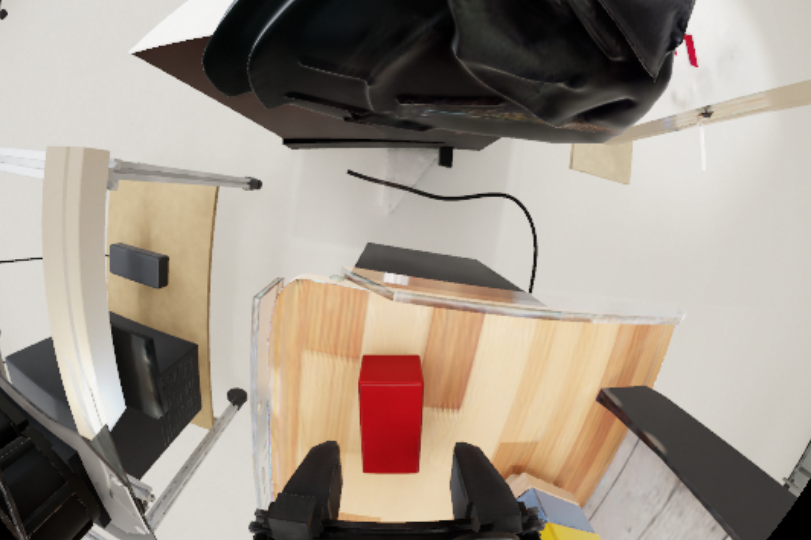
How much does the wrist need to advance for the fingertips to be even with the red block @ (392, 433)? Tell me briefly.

Around 1.7 centimeters forward.

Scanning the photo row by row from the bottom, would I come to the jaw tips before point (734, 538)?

No.

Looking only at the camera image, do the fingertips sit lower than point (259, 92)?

Yes.

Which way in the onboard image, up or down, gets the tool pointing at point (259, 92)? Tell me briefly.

Shift up.

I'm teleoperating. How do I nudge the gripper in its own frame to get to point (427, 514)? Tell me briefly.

Move 2.4 centimeters to the right, 10.6 centimeters down and 4.9 centimeters forward.

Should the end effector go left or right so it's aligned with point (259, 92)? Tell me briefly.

Left, as far as I can tell.

